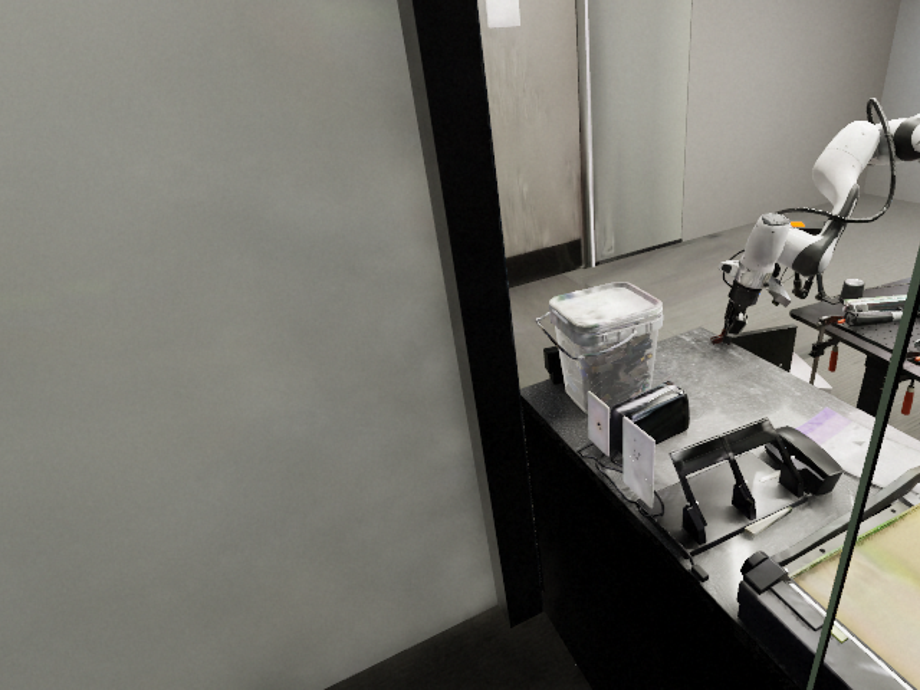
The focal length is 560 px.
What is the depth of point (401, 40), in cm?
109.7
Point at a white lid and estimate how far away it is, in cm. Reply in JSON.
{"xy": [605, 315], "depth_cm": 125.4}
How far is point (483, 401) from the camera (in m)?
1.405
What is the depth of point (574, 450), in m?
1.221
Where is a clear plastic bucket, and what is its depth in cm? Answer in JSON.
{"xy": [615, 352], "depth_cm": 125.3}
